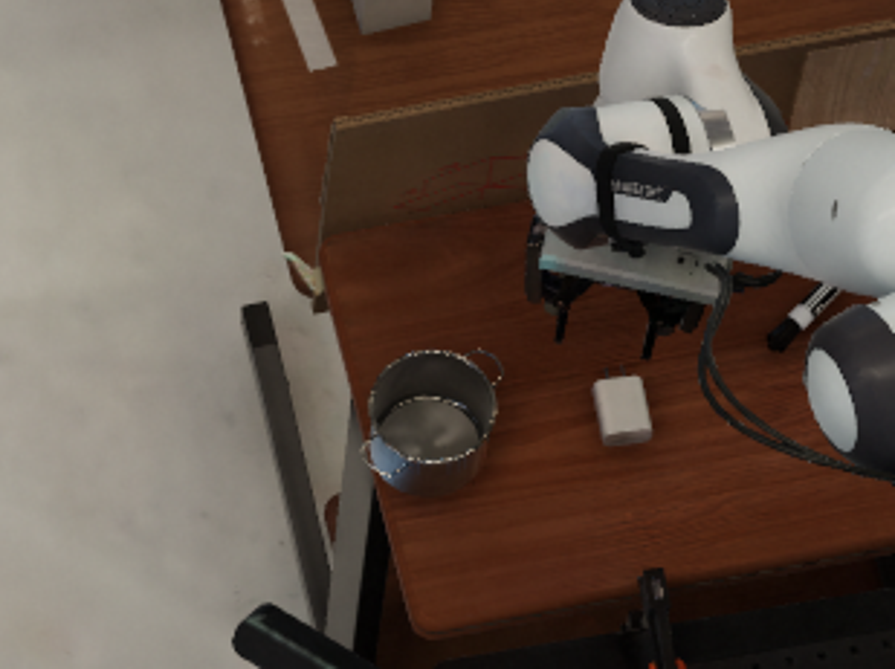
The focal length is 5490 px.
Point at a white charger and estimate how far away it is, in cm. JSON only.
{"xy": [624, 401], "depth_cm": 421.9}
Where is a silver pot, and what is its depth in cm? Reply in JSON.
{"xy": [438, 406], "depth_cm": 423.8}
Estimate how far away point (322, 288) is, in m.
4.297
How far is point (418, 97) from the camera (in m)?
4.519
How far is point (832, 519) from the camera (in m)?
4.199
